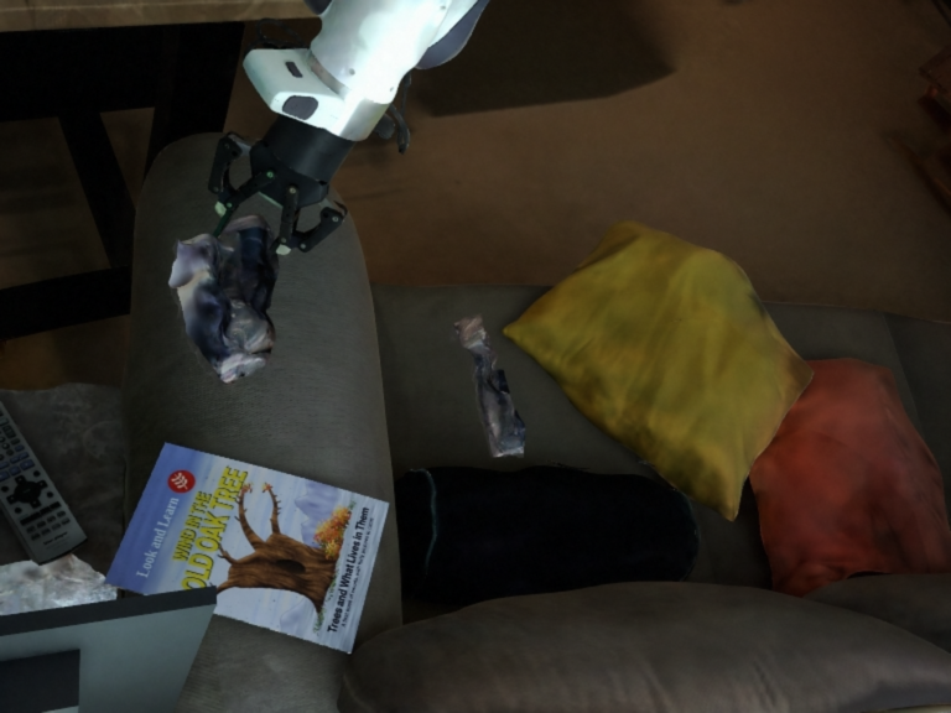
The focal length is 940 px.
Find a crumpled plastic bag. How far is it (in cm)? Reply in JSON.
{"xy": [223, 281], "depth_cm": 93.0}
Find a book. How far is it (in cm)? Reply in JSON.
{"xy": [197, 539], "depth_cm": 85.6}
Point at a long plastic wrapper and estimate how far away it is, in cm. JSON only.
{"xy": [499, 422], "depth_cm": 132.1}
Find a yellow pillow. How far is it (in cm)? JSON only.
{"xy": [677, 368], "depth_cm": 137.8}
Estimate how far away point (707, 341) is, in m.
1.398
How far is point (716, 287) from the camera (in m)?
1.455
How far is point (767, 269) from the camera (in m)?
2.455
